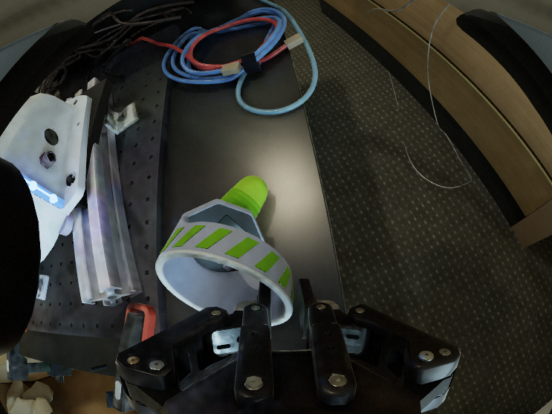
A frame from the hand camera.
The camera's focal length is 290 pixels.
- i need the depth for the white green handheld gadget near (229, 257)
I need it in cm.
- Looks like 13.8 centimetres.
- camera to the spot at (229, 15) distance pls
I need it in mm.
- Estimated at 380 millimetres.
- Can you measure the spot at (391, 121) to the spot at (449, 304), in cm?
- roughly 70.3 centimetres
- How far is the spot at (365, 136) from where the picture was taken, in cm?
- Around 106.3 centimetres.
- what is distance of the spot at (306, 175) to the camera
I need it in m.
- The depth is 0.254 metres.
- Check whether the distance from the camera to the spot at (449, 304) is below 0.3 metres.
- No.
